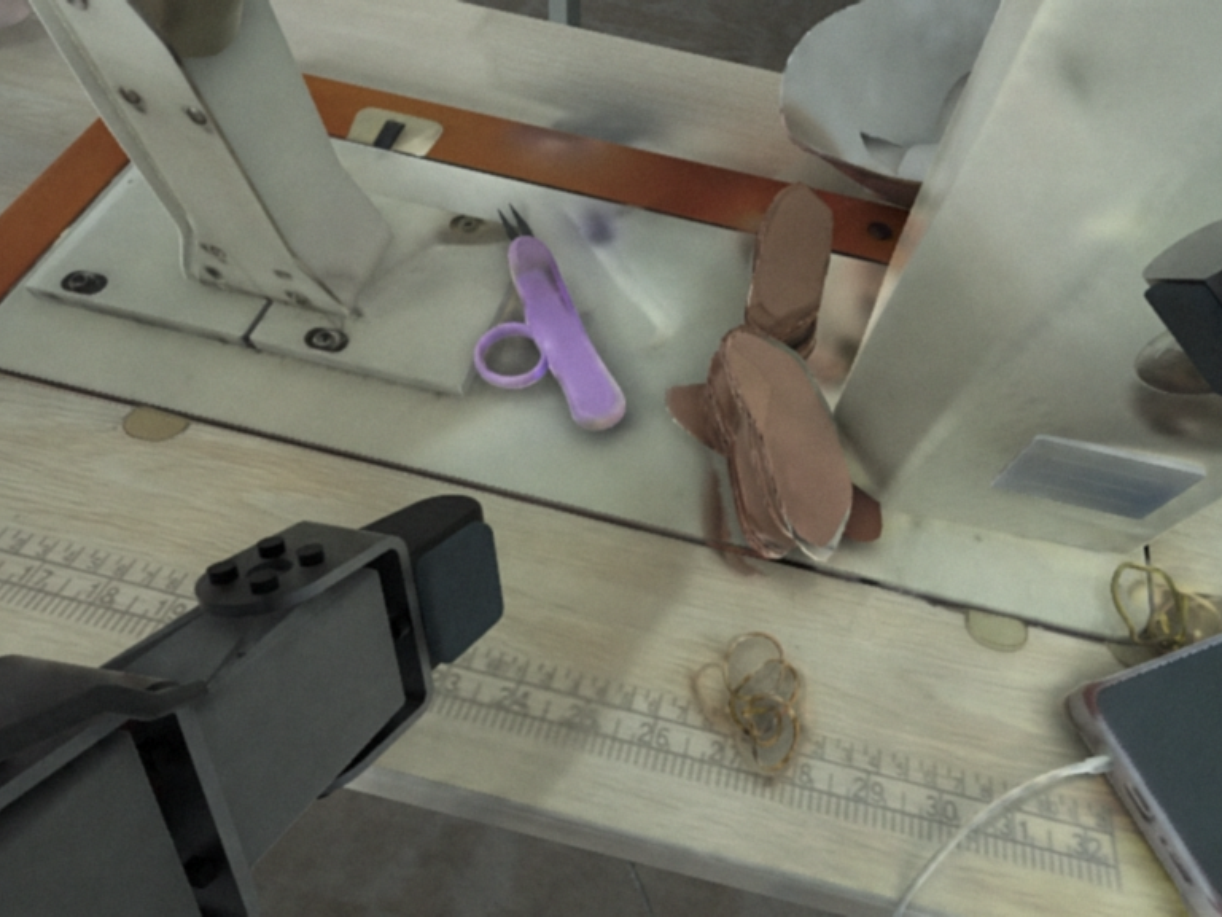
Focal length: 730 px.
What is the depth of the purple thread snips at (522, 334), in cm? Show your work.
True size ≈ 5.0 cm
Endpoints: (474, 359), (574, 308)
Size in the image = √((574 - 474)² + (359 - 308)²) = 112 px
Distance = focal length · true size / size in the image = 730 · 5.0 / 112 = 32.6 cm
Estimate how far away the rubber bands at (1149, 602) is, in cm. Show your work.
True size ≈ 3.1 cm
Endpoints: (1141, 646), (1156, 568)
Size in the image = √((1156 - 1141)² + (646 - 568)²) = 79 px
Distance = focal length · true size / size in the image = 730 · 3.1 / 79 = 28.6 cm
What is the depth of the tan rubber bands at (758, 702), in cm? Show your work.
True size ≈ 2.5 cm
Endpoints: (730, 708), (796, 695)
Size in the image = √((796 - 730)² + (708 - 695)²) = 67 px
Distance = focal length · true size / size in the image = 730 · 2.5 / 67 = 27.2 cm
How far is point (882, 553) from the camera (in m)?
0.307
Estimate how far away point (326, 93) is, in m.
0.413
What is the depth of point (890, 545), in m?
0.309
